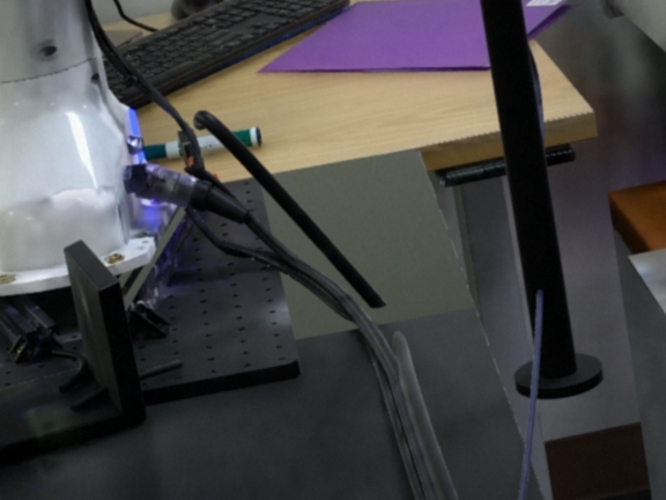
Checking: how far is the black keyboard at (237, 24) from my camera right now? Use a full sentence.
The distance between the camera and the black keyboard at (237, 24) comes out to 3.34m.

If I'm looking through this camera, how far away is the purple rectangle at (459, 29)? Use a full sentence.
From the viewpoint of this photo, the purple rectangle at (459, 29) is 3.20m away.

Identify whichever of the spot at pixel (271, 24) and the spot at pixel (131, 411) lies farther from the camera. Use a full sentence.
Between the spot at pixel (271, 24) and the spot at pixel (131, 411), the greater distance from the camera belongs to the spot at pixel (271, 24).

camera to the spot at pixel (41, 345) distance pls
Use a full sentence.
Seen from the camera, the spot at pixel (41, 345) lies at a depth of 2.20m.

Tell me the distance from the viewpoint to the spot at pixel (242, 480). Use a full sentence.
In this image, the depth of the spot at pixel (242, 480) is roughly 1.96m.

